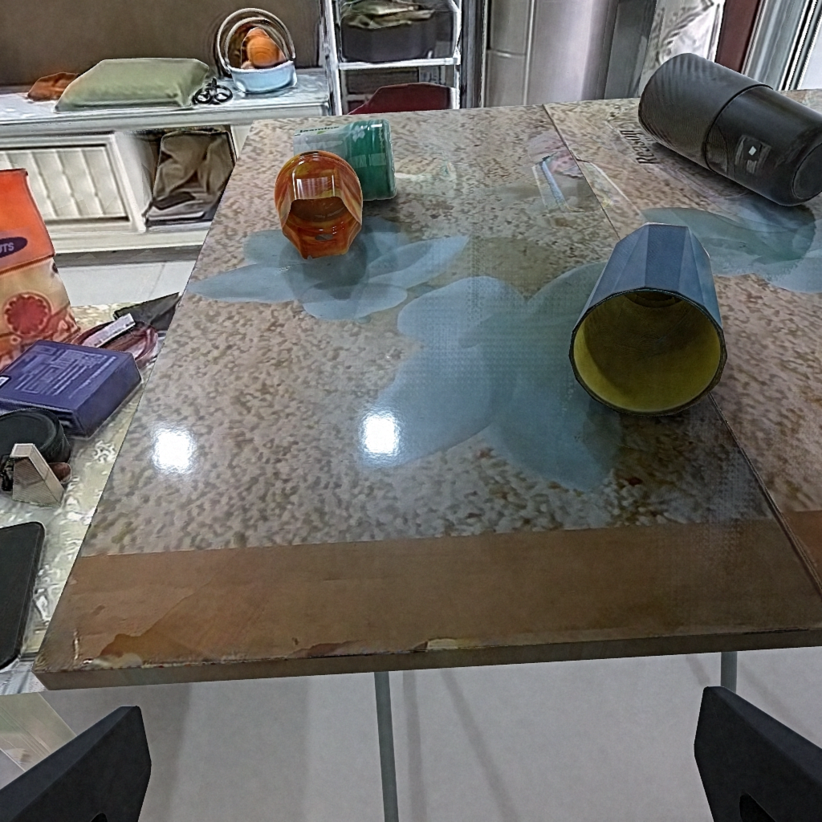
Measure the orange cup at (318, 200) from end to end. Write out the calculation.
Real size ≈ 7.7 cm
Endpoints: (312, 151), (326, 255)
Size in pixels = √((326 − 312)² + (255 − 151)²) = 105 px
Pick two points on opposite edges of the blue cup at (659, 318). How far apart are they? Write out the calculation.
Real size ≈ 7.4 cm
Endpoints: (571, 335), (718, 307)
Size in pixels = √((718 − 571)² + (335 − 307)²) = 150 px
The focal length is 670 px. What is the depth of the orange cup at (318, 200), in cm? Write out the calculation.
Depth = focal length × real size / size in pixels = 670 × 7.7 / 105 = 49.1 cm
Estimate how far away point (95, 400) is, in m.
0.811
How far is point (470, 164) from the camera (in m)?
0.643
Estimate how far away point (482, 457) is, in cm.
35.2
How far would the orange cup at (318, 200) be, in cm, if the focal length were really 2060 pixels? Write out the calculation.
Depth = focal length × real size / size in pixels = 2060 × 7.7 / 105 = 151.1 cm
